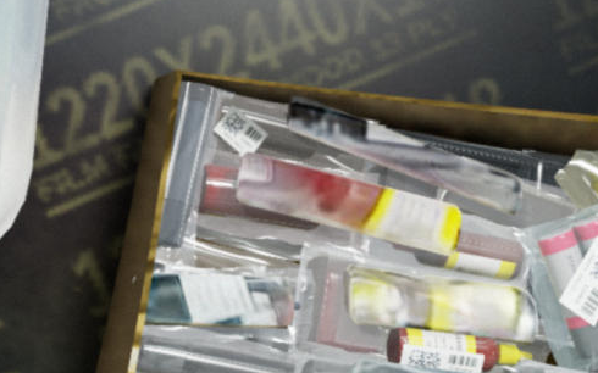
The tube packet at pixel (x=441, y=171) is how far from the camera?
1.36 m.
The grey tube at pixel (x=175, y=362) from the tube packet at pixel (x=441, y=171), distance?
0.19 m.
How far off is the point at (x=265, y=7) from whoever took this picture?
1.43 m.
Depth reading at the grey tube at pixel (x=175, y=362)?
1.34 m.
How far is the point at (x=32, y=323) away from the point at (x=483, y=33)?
0.34 m.
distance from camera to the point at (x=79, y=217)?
1.38 m.
